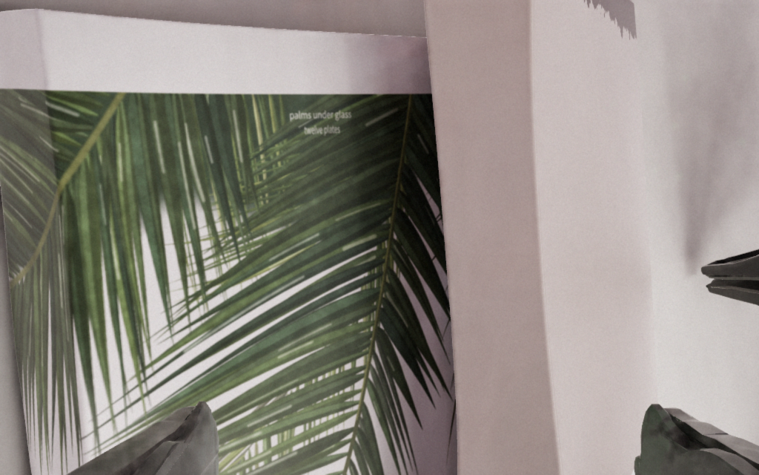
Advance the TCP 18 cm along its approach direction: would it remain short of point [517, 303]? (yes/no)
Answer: no
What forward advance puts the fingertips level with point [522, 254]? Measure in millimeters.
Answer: 95 mm along the approach axis.
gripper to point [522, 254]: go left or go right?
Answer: Right, that's it.
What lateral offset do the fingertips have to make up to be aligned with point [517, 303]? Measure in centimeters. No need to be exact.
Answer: That's 3 cm right.
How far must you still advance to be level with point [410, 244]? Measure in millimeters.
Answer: 132 mm more.
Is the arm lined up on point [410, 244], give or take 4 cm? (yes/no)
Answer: no
